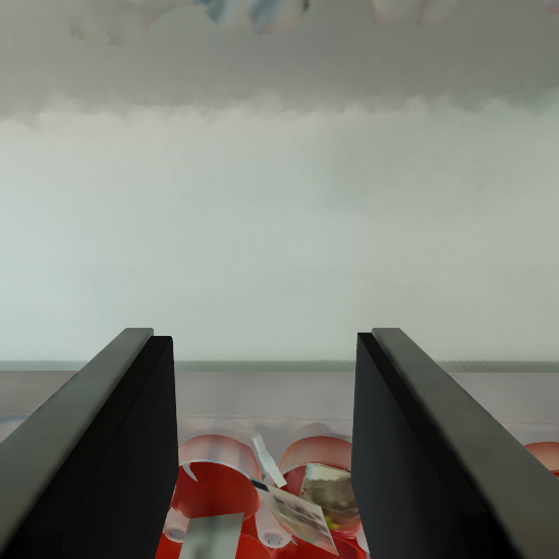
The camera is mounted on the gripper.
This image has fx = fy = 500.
A string stretched from the slip at x=213, y=540 to point x=344, y=437 would measure 0.05 m.
Of the slip at x=213, y=540 and point x=21, y=374, the camera is farther from point x=21, y=374.
Checking point x=183, y=376 against point x=471, y=439, the one with less depth is point x=471, y=439.
